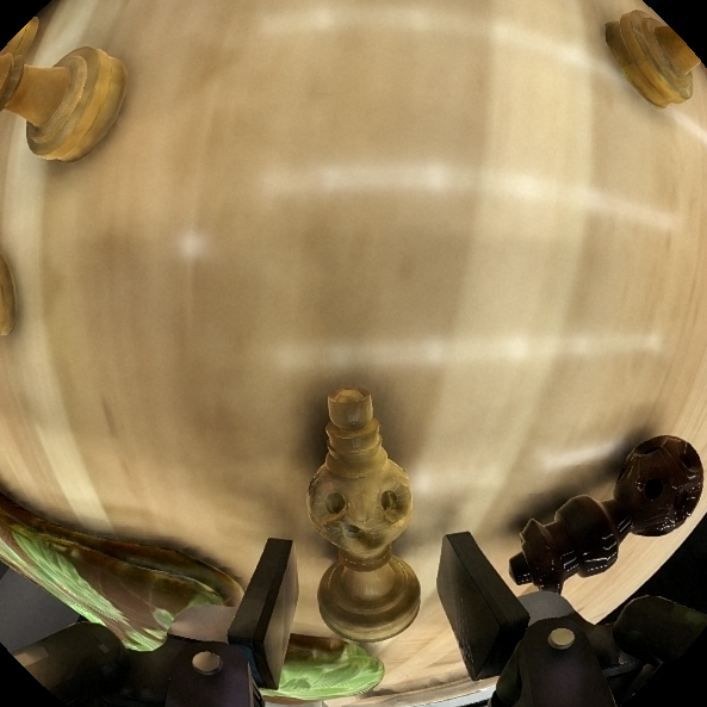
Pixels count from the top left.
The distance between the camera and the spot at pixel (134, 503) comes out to 79 millimetres.
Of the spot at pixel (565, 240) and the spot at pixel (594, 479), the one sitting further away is the spot at pixel (594, 479).
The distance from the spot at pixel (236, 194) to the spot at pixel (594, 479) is 125 millimetres.
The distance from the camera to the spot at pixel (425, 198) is 50 millimetres.
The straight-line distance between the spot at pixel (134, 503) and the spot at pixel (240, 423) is 62 millimetres.
